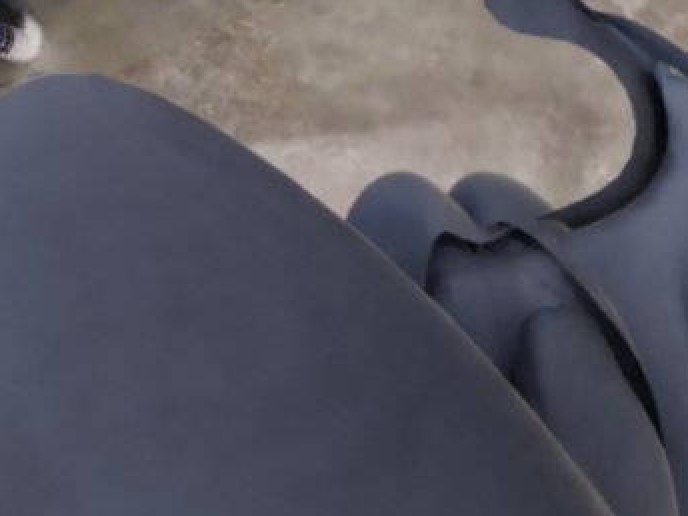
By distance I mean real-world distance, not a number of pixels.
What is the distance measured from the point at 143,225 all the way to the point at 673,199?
11.5 centimetres

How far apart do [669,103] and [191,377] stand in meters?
0.129

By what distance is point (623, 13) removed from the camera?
128.4 cm

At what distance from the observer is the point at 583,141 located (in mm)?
1297

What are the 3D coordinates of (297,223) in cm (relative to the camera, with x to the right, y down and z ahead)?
(-0.5, -0.4, 13.0)

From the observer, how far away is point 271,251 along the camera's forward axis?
12.7 cm

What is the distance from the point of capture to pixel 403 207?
19.5cm

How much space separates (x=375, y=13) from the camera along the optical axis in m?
1.428

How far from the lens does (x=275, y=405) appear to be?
0.121 metres

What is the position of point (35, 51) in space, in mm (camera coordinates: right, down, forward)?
(-459, -308, 1685)

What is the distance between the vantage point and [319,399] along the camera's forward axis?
0.122 metres

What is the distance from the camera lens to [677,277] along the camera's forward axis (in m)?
0.207

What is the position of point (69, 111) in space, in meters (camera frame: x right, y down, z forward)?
(-0.032, -0.017, 0.134)

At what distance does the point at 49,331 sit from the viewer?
0.124 metres

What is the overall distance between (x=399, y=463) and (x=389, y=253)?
7.5cm
